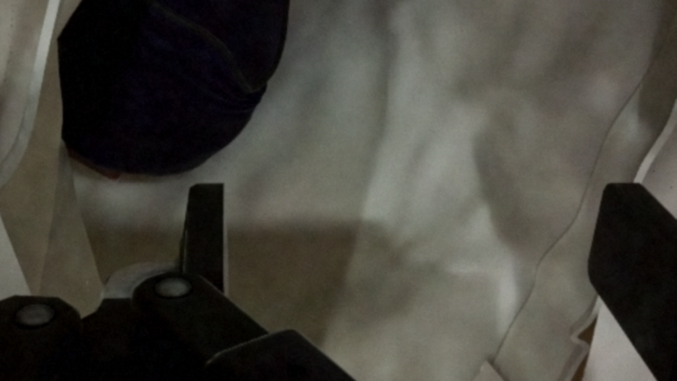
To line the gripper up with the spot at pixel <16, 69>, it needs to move 3.0 inches to the left.
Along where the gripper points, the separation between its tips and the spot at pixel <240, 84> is 6.5 inches.
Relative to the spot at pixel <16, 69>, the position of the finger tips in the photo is lower.
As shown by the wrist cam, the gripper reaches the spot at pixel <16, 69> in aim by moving up.
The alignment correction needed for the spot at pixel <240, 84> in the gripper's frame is 1.3 inches to the left and 0.9 inches down.
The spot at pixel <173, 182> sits 10.3 inches from the gripper's fingertips.
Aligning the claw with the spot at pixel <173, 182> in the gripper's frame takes 2.7 inches to the left and 3.7 inches down.
